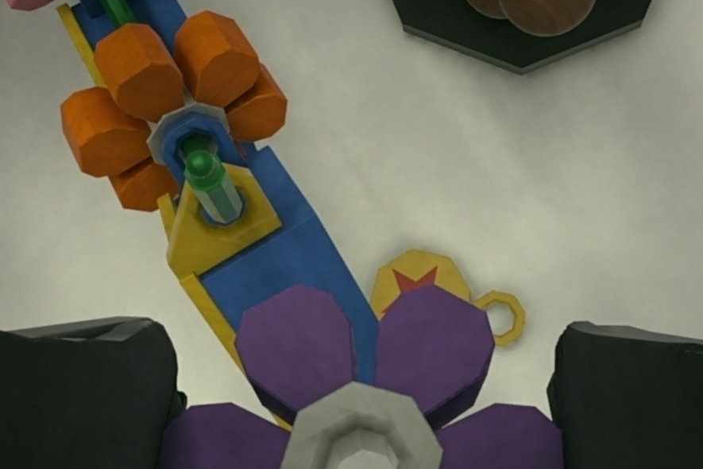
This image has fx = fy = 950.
Distance of the lei seen at (214, 201) from the lens, in mm?
128 mm

Distance of the orange flower bead seen at (127, 154) from the lens, in mm?
193 mm

Does the extended centerline of the gripper come within 30 mm of the orange flower bead seen at (127, 154)? Answer yes or no.
no

Should the end effector go left or right so it's aligned with the lei seen at (214, 201)?
left

